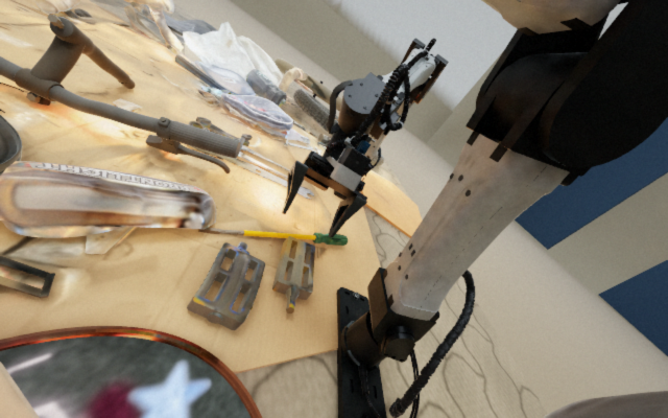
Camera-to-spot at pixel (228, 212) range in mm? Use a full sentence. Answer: Looking through the camera, the spot at pixel (228, 212) is about 427 mm away.
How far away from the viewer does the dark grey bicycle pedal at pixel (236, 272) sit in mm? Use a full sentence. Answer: The z-distance from the camera to the dark grey bicycle pedal at pixel (236, 272) is 317 mm.
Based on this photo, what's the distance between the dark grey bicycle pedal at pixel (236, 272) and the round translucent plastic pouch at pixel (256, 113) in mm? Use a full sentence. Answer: The distance from the dark grey bicycle pedal at pixel (236, 272) to the round translucent plastic pouch at pixel (256, 113) is 596 mm.
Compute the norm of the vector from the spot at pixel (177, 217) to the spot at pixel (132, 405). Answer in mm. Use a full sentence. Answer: Measured in 3D, the distance from the spot at pixel (177, 217) to the spot at pixel (132, 405) is 211 mm.
